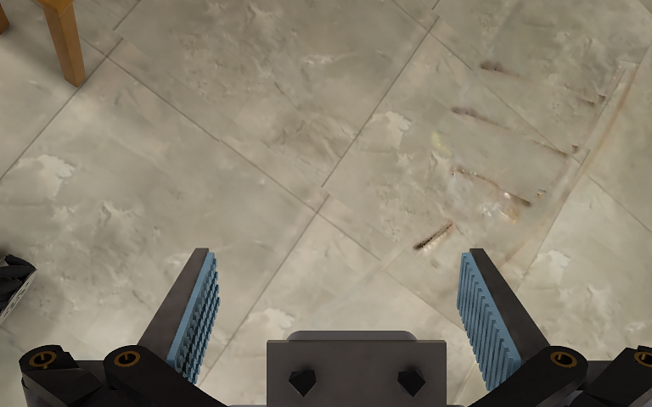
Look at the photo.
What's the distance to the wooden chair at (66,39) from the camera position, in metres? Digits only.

1.030

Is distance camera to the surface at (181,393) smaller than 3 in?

no

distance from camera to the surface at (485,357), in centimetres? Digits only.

17.7

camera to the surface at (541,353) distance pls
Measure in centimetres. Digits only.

14.5

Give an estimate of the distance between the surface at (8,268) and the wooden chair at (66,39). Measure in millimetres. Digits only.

441

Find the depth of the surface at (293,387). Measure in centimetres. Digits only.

8.8

